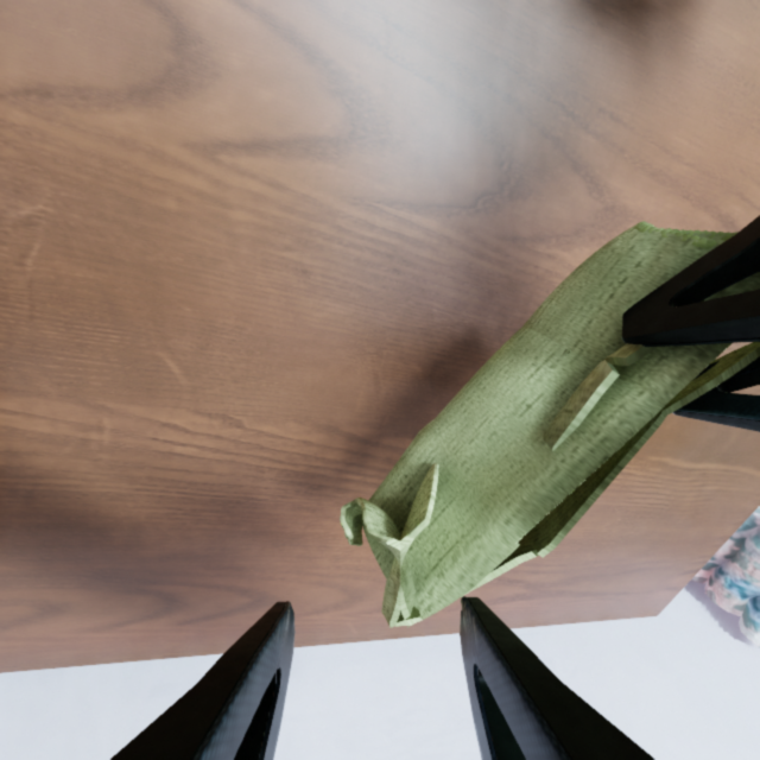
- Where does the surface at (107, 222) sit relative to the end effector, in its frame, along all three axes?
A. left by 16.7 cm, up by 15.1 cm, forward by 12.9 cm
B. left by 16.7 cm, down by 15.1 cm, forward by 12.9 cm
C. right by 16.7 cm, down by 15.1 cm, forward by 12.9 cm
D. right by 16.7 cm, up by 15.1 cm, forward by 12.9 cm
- A
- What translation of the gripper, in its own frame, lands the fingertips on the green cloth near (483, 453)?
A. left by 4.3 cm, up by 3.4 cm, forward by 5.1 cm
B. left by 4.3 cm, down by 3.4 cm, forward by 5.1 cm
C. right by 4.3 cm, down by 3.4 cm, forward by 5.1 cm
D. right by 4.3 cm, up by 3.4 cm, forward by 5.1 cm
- D
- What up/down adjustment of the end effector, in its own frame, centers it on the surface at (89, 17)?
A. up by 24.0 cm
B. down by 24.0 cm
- A
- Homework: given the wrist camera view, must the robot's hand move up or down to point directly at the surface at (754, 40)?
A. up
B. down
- A
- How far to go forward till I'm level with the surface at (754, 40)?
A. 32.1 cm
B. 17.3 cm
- B
